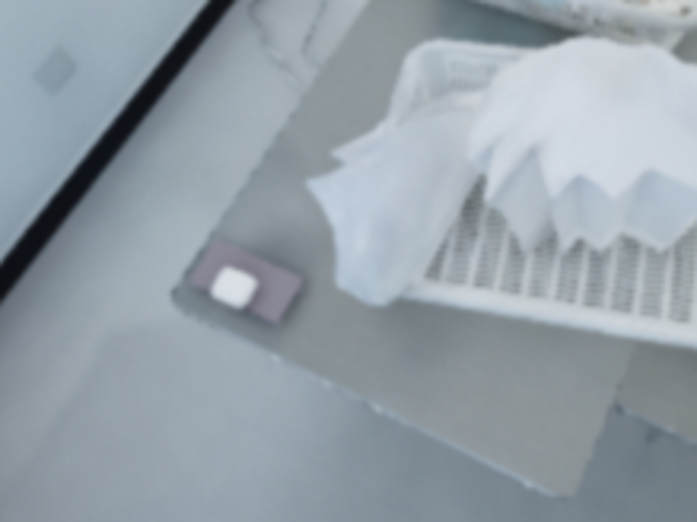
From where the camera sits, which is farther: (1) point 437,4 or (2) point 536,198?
(1) point 437,4

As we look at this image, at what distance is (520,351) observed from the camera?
3.098ft

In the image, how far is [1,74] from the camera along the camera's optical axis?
5.877 feet

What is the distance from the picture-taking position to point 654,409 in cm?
87.7

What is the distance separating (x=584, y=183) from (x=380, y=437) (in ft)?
3.375

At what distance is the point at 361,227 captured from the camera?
86.7 centimetres

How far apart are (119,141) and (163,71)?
0.231 metres

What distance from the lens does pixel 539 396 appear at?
91.8cm

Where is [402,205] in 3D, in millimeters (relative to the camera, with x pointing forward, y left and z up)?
(889, -70, 67)

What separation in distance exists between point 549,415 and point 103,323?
1.367 metres

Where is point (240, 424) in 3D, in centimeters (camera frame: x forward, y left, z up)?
(180.2, 23.1, -37.3)

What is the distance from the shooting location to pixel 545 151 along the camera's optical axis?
2.719 feet

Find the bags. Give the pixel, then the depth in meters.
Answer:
[555,148], 0.827 meters

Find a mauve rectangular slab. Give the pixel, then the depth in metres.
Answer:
[265, 307], 1.044 metres

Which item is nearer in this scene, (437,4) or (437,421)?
(437,421)

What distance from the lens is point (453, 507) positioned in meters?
1.614

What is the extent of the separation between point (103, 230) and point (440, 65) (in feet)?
4.354

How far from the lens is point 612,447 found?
1.571 metres
